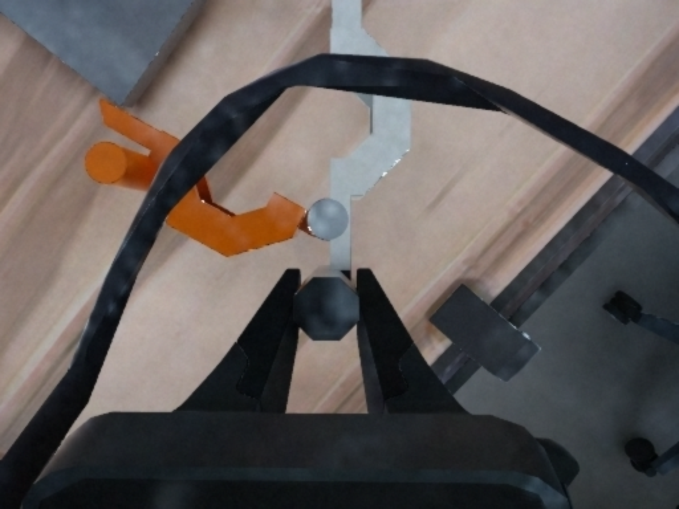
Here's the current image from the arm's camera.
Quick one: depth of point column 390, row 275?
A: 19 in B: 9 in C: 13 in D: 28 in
B
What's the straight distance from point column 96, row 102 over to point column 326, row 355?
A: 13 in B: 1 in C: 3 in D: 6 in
D
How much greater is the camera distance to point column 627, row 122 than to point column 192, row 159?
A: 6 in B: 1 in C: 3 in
A
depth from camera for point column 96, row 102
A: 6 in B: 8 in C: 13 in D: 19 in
B
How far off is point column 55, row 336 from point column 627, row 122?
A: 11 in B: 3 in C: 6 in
A
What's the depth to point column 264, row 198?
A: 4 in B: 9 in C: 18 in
B
